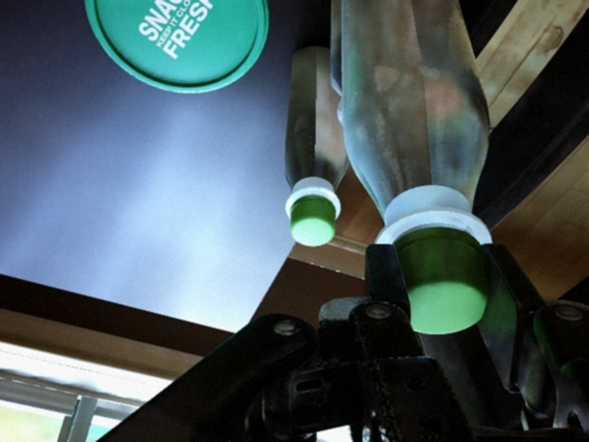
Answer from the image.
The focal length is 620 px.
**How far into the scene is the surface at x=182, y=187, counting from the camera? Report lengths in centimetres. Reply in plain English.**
Somewhere near 54.5 cm.

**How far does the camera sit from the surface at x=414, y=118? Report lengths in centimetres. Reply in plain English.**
Roughly 18.3 cm from the viewpoint.

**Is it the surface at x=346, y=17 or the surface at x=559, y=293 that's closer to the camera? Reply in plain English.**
The surface at x=346, y=17.

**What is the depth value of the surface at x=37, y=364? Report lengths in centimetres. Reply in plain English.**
117.8 cm.

